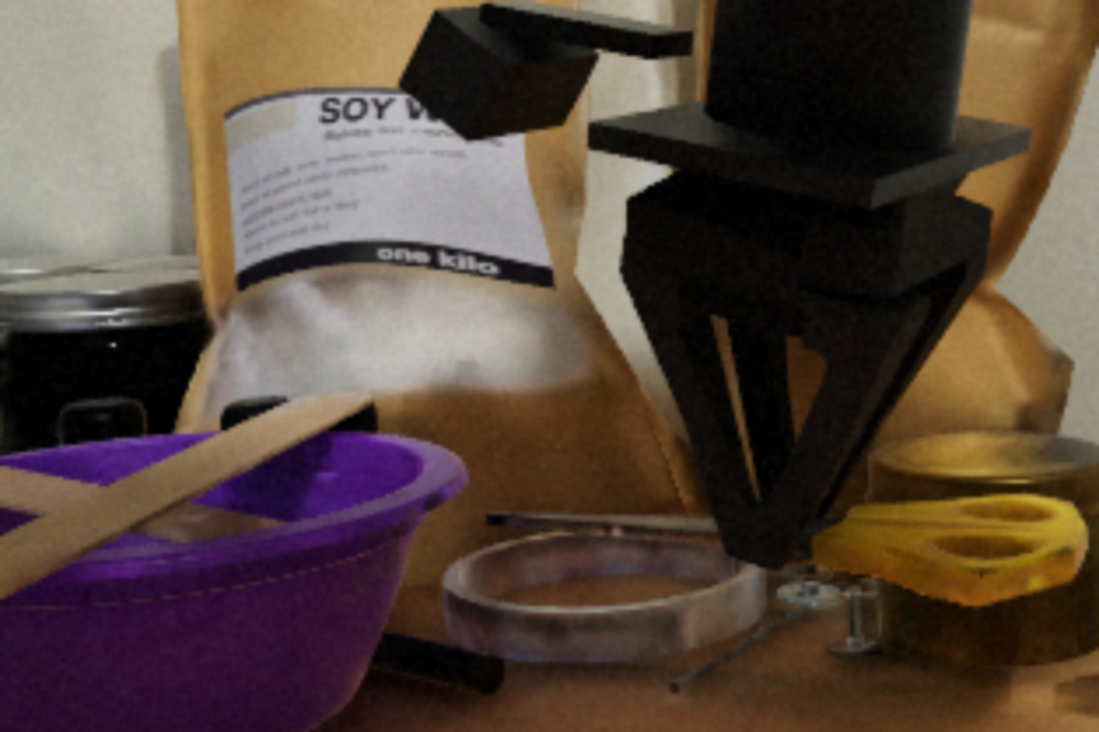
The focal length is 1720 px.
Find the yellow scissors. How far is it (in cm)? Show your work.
Pixel: (1013, 541)
Endpoints: (812, 563), (1088, 542)
Span in pixels = √((1088 - 812)² + (563 - 542)²) = 277 px
Real span ≈ 6.2 cm
Distance = focal length · real span / span in pixels = 1720 · 6.2 / 277 = 38.5 cm
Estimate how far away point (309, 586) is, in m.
0.393
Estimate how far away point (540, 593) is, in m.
0.535
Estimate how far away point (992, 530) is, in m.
0.390
